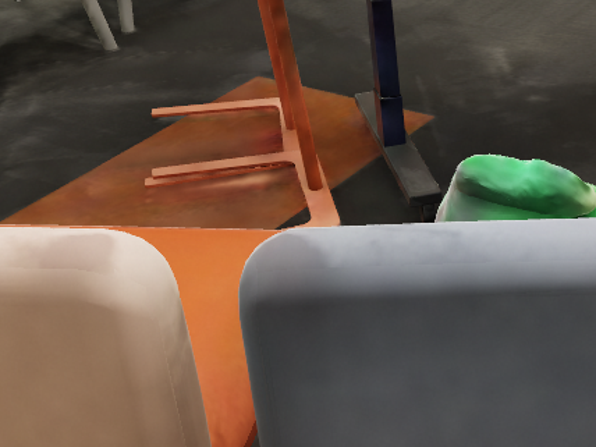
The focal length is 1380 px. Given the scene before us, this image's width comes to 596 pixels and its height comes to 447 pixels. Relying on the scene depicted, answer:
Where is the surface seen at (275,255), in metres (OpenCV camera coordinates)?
(-0.024, 0.034, 1.471)

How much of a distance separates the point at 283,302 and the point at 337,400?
0.136 m

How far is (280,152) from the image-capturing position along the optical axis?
342.3 cm

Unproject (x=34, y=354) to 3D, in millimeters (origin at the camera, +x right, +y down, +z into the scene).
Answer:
(-289, 144, 1566)

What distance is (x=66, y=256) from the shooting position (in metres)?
1.521

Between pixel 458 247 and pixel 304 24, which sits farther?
pixel 304 24

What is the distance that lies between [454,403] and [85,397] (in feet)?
1.358

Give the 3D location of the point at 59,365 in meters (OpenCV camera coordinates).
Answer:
(-0.262, 0.156, 1.566)

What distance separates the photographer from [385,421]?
59.97 inches

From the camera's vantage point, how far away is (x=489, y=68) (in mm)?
3785

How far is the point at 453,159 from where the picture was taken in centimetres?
333.3

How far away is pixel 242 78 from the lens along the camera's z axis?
391.0 centimetres

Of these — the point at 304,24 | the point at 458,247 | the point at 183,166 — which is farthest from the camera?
the point at 304,24

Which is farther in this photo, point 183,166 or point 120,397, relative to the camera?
point 183,166

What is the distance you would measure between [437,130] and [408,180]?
429 mm

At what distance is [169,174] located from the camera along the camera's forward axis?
3386 mm

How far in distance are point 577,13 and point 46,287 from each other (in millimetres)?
2876

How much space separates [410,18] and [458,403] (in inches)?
110.66

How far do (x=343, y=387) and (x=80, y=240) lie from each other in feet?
1.080

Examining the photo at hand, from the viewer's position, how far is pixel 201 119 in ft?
12.135

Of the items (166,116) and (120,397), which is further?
(166,116)

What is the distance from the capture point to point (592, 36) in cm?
390.6

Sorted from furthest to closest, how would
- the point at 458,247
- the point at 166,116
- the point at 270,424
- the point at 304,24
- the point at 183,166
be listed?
the point at 304,24 > the point at 166,116 > the point at 183,166 > the point at 270,424 > the point at 458,247
